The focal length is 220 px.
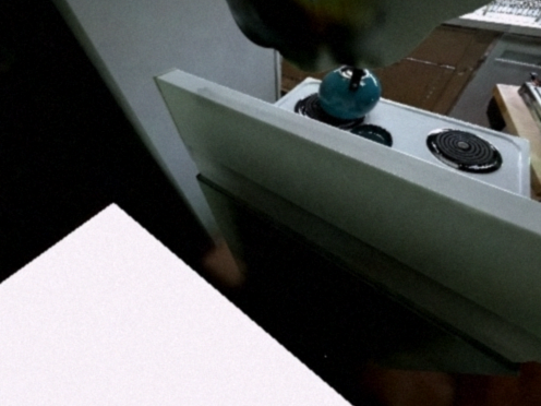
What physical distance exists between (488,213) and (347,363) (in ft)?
3.75

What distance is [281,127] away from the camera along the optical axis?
30.2 centimetres

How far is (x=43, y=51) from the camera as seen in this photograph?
2.303 ft

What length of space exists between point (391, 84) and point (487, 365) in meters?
1.84

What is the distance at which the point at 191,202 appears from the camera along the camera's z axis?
1.00 meters

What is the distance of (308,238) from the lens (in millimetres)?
505

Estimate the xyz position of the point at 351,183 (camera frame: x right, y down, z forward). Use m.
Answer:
(0.112, -0.028, 0.289)

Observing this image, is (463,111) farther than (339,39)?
Yes

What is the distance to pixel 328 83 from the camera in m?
0.64

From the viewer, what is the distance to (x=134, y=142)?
80.6cm

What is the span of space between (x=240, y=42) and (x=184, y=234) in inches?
46.23

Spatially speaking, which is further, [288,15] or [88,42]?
[88,42]

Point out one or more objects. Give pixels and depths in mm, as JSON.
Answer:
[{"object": "teal stove top kettle", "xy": [361, 102], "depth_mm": 619}]

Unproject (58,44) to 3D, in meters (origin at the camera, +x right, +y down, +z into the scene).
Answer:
(-0.563, -0.428, 0.579)

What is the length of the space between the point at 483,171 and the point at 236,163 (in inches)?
25.11

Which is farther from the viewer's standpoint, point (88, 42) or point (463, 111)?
point (463, 111)

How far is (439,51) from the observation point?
1.32 meters

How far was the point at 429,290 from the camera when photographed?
0.36 meters
